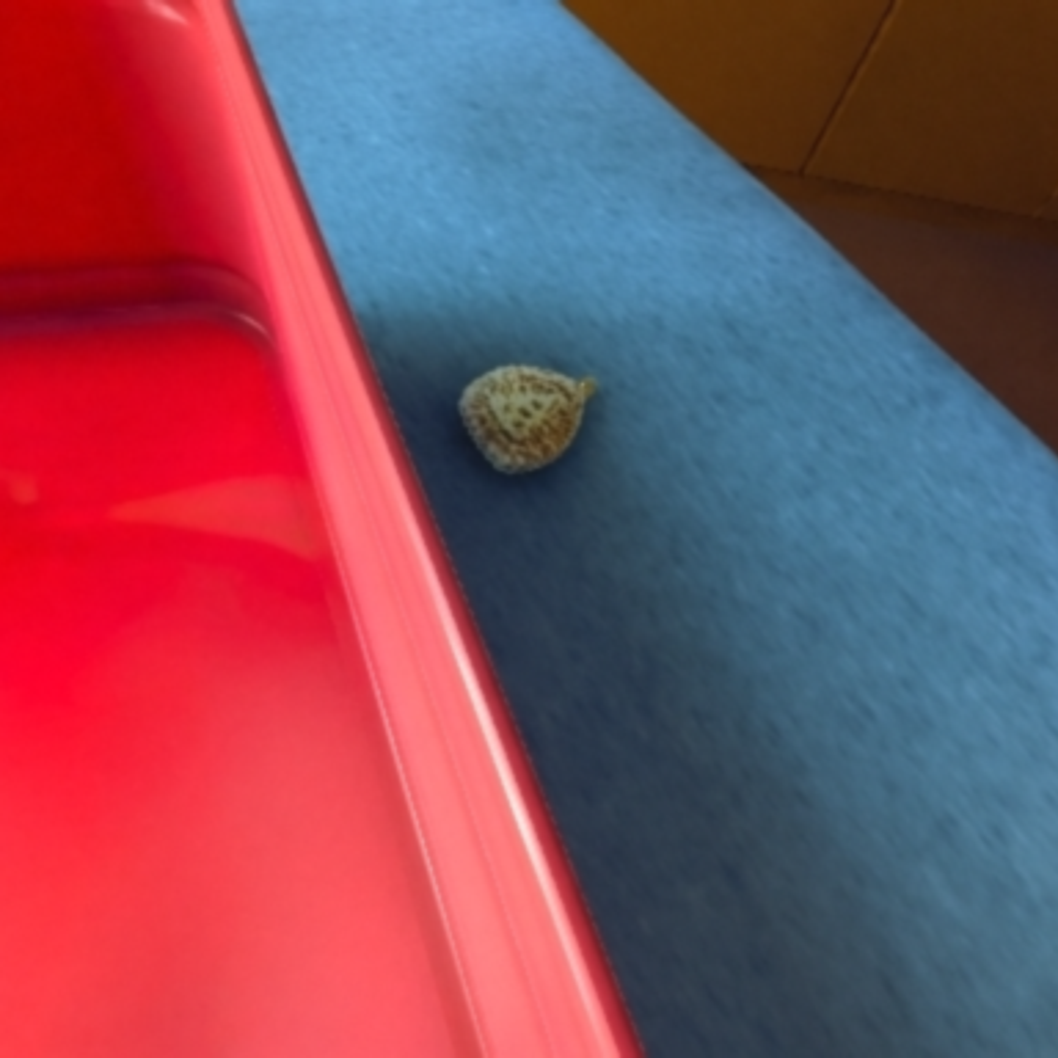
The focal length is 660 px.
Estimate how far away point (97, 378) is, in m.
0.11
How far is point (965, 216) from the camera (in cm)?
118.9
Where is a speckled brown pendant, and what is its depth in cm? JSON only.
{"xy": [549, 406], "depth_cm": 12.7}
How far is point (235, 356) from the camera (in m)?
0.12
